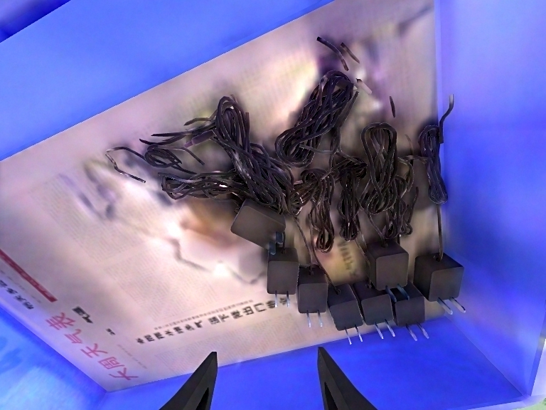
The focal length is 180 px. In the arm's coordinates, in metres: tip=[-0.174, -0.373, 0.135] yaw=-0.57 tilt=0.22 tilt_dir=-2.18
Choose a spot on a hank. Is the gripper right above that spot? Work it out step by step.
Hank: pixel (340, 82)
Where the gripper would land: (270, 261)
Gap right in the image ≈ 0.058 m
Gap up in the image ≈ 0.162 m
Image right, in the arm's axes = (cos(yaw), sin(yaw)) = (cos(-0.57), sin(-0.57)) = (0.842, -0.540)
Image up, in the arm's axes = (-sin(yaw), cos(yaw)) = (0.540, 0.842)
Move = gap right × image right + gap up × image up = 0.058 × (0.842, -0.540) + 0.162 × (0.540, 0.842) = (0.136, 0.105) m
New position = tip + move = (-0.174, -0.373) + (0.136, 0.105) = (-0.038, -0.268) m
Length of the move = √(0.136² + 0.105²) = 0.172 m
Lined up (within 0.02 m)? 0.172 ≥ 0.02, so no
